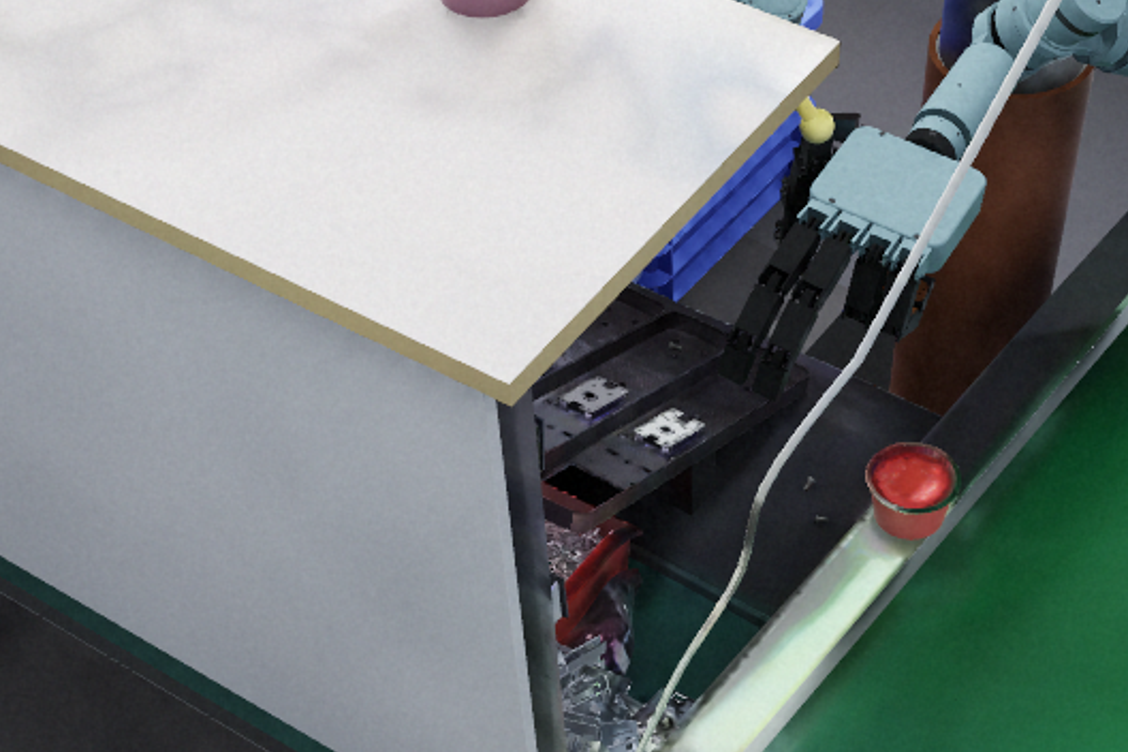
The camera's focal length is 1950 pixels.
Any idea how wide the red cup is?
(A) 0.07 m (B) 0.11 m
A
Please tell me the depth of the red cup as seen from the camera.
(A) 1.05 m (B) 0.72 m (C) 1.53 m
C
